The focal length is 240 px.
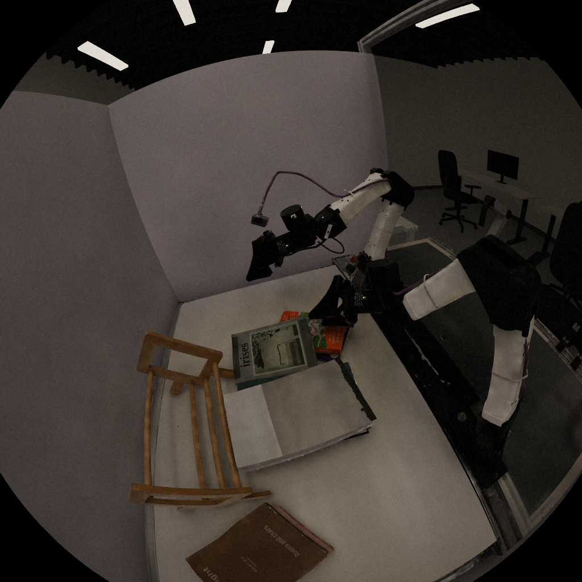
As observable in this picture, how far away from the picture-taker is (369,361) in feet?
1.975

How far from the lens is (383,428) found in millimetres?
443

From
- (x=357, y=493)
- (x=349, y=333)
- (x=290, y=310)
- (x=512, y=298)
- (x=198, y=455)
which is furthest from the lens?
(x=290, y=310)

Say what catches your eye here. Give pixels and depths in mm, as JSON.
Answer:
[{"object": "brown book", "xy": [260, 548], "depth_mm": 222}, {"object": "wooden rack", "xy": [146, 493], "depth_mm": 202}, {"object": "pink book", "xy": [300, 527], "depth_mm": 275}]

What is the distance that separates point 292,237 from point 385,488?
0.629 meters

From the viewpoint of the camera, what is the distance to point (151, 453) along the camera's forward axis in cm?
45.3

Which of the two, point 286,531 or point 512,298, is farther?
point 286,531

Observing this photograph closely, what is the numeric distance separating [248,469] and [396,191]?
0.754 meters

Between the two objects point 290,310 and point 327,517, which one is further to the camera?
point 290,310

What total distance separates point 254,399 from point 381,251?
553mm

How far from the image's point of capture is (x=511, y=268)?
22.3 centimetres

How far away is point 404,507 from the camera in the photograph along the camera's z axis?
0.284 meters

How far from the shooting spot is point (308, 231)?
1.943 ft

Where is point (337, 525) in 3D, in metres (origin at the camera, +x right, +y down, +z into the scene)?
(0.089, 0.450, 0.287)

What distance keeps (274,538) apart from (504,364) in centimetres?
45.8

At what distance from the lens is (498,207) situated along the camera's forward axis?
27.16 inches

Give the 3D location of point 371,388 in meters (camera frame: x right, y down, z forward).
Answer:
(0.201, 0.244, 0.535)

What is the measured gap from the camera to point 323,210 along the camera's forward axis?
0.625m
